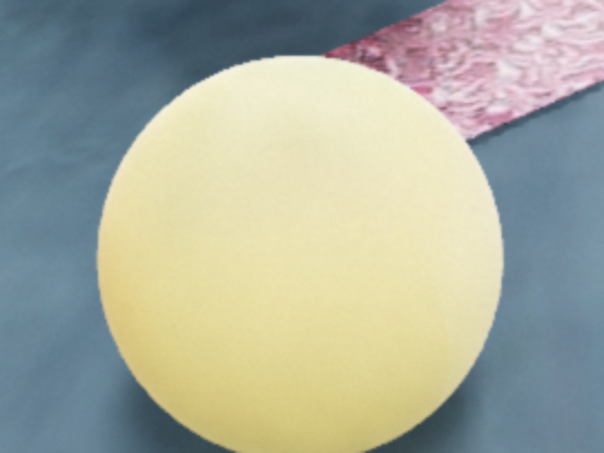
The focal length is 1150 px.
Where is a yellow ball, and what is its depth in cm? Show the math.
Pixel: (337, 329)
Endpoints: (98, 258), (501, 258)
Size in pixels = 501 - 98 = 403 px
True size ≈ 5.8 cm
Depth = focal length * true size / size in pixels = 1150 * 5.8 / 403 = 16.6 cm
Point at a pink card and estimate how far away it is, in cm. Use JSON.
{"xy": [484, 34], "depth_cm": 28.8}
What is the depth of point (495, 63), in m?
0.277
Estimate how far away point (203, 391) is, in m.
0.160
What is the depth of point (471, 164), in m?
0.166
